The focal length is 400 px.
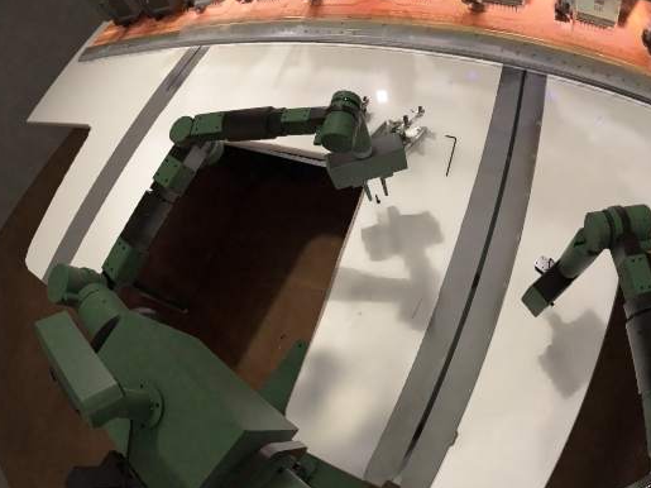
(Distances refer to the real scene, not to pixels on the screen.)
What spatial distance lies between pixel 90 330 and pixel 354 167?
585mm

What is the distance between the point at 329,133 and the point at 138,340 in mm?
417

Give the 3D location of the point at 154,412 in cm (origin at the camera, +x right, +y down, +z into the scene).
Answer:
(-22.2, 22.1, 45.6)

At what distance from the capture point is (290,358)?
138.2 cm

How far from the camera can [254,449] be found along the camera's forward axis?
484 mm

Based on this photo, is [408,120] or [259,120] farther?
[408,120]

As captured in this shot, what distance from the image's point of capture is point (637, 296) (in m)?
0.374

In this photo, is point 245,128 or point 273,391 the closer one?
point 245,128

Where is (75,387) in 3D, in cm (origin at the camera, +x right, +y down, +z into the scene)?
(-23.1, 13.2, 30.1)

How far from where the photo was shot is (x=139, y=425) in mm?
453

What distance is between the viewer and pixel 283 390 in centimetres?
133.7

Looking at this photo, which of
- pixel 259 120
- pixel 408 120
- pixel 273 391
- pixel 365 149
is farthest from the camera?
pixel 273 391

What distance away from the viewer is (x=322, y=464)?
3.901ft

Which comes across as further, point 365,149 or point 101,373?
point 365,149

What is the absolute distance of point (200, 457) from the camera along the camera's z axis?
422 mm

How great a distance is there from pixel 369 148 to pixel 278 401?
0.976 meters

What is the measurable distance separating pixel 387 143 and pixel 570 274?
0.409 meters

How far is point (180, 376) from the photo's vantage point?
0.476 meters

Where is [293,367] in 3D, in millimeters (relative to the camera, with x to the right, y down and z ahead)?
(-109, 437, 1364)

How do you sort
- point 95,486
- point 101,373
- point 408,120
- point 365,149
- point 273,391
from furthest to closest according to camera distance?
1. point 273,391
2. point 408,120
3. point 365,149
4. point 95,486
5. point 101,373

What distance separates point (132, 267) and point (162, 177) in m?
0.199

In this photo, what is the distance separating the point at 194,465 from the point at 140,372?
0.511ft

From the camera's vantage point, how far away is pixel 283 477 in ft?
1.497
